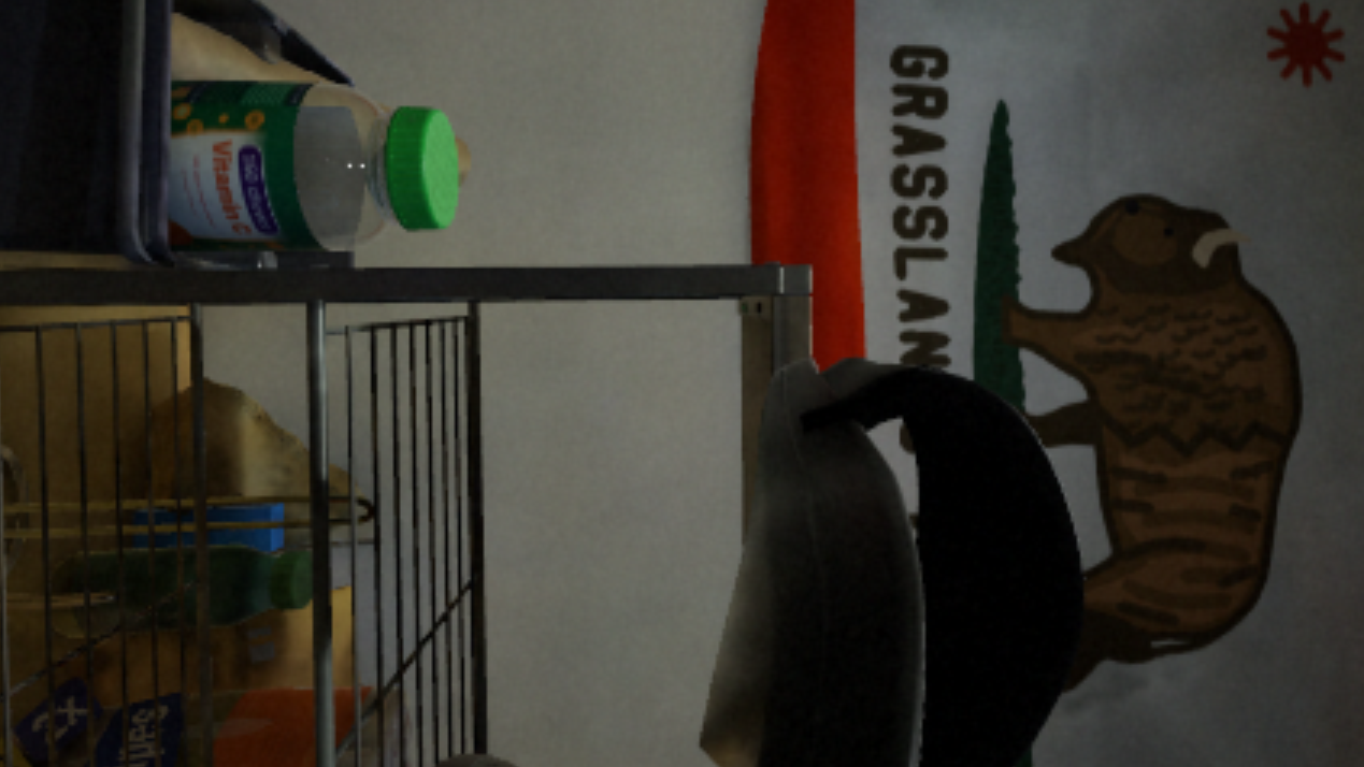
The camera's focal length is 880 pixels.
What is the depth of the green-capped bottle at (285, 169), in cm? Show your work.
Real span ≈ 7.7 cm
Edge pixels: (285, 80), (285, 251)
Apparent span = 251 - 80 = 171 px
Distance from the camera = focal length · real span / apparent span = 880 · 7.7 / 171 = 39.6 cm
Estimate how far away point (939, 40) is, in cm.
114.5
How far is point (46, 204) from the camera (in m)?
0.369
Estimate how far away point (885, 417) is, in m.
0.198
